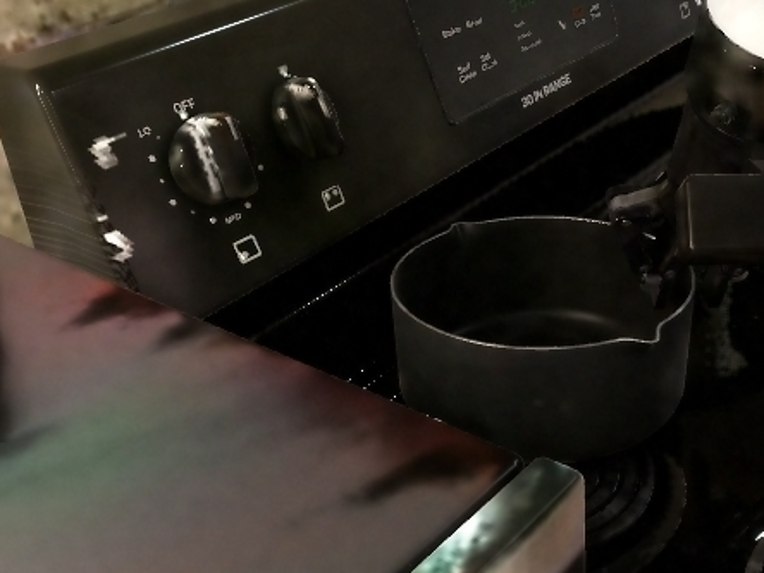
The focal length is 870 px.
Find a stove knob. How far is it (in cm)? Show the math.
Pixel: (205, 172)
Edges: (203, 113), (221, 202)
Size in the image = sqrt((221 - 203)**2 + (202 - 113)**2) = 91 px
Real size ~ 4.8 cm
Depth = focal length * real size / size in the image = 870 * 4.8 / 91 = 45.9 cm
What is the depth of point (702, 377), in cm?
65.2
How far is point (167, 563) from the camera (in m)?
0.231
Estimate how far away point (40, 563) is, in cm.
23.5
